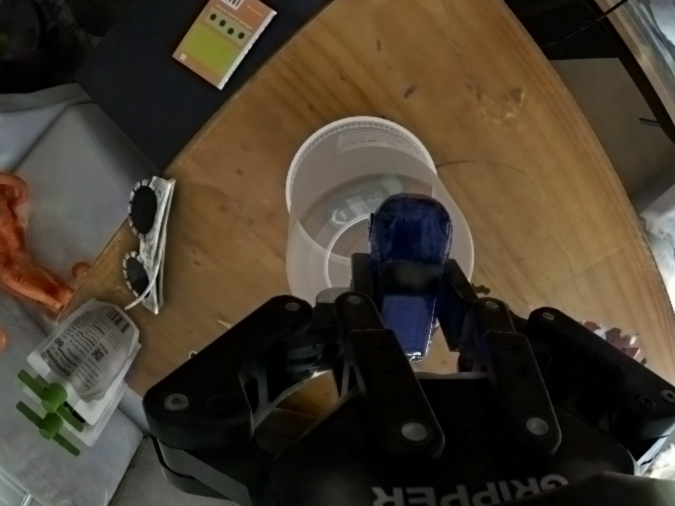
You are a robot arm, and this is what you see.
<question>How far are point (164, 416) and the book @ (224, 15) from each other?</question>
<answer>827 mm.</answer>
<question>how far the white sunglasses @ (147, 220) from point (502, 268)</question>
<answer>296 mm.</answer>
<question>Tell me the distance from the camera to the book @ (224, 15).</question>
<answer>701 mm.</answer>
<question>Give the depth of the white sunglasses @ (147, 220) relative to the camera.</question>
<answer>298 mm.</answer>
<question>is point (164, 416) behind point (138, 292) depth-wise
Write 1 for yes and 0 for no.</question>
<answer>0</answer>
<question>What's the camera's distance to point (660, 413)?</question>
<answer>73 mm.</answer>
